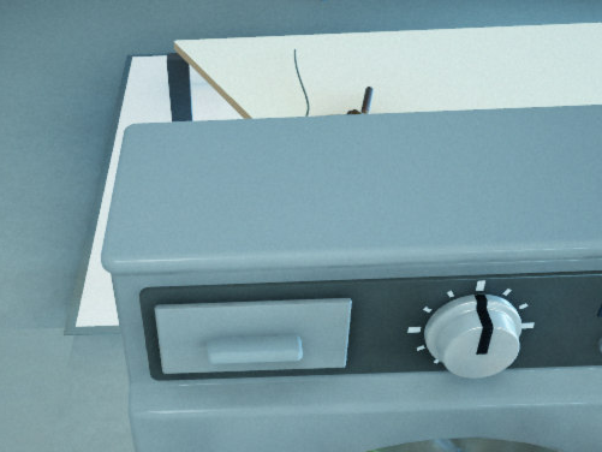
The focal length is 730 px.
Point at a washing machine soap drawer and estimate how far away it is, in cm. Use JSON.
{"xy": [222, 328], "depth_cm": 38.3}
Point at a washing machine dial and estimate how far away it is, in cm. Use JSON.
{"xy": [457, 325], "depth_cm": 37.2}
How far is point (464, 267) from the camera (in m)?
0.369
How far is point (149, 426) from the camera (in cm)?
41.4
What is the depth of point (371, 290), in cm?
37.4
